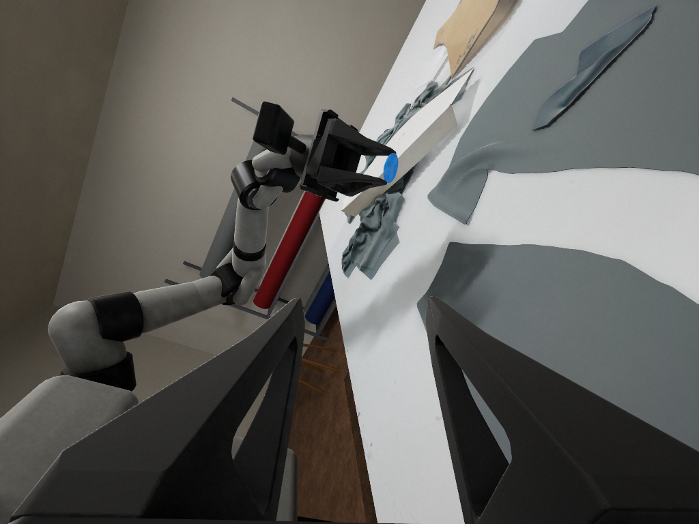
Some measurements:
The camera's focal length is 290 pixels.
The depth at the small grey fabric scrap seen at x=614, y=42 is 29.3 cm.
The depth of the spot at x=633, y=30 is 27.8 cm.
The z-distance from the camera to the spot at x=496, y=269 is 31.2 cm.
The spot at x=243, y=445 sits 8.7 cm from the camera.
Between the spot at x=93, y=312 and the spot at x=607, y=26, the lens is nearest to the spot at x=607, y=26.
The segment joining the small grey fabric scrap seen at x=614, y=42 and the spot at x=633, y=30 has a length of 1.5 cm.
The distance between the camera and the spot at x=476, y=1 comes out to 61.2 cm.
The range from the camera to the spot at x=265, y=372 is 7.4 cm.
